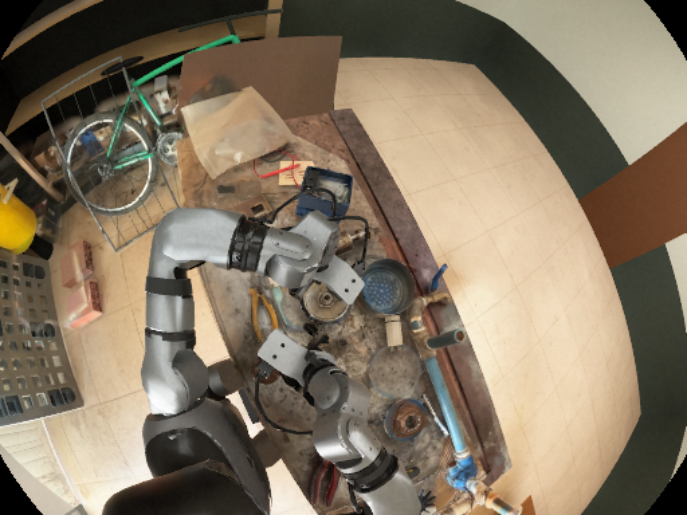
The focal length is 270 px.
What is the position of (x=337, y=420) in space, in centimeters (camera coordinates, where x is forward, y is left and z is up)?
(26.0, 0.7, -17.7)

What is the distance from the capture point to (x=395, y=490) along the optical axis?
9.18 inches

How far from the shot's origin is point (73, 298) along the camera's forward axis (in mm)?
1015

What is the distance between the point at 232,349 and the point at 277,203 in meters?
0.347

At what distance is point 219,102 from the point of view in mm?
651

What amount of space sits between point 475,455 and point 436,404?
21.4 centimetres

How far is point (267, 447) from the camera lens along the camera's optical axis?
58.3 centimetres

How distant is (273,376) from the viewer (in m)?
0.495

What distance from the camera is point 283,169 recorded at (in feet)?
2.123

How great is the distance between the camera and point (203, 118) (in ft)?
2.026

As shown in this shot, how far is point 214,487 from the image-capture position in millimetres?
116

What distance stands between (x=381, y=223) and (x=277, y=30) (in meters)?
1.287

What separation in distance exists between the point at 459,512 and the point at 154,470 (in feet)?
1.878

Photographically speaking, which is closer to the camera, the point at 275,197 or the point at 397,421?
the point at 397,421

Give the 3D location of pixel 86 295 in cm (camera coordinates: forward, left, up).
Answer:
(104.5, 145.1, -21.6)

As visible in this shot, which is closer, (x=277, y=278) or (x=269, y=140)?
(x=277, y=278)

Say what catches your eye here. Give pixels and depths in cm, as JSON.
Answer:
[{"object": "pink brick", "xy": [73, 270], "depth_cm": 106.0}, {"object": "open metal cylinder", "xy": [396, 290], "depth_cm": 62.4}, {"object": "beige rectangular sheet", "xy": [224, 132], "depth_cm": 60.0}, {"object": "rusty blue housing", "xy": [411, 417], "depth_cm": 51.3}]

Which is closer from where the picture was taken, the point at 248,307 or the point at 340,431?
the point at 340,431
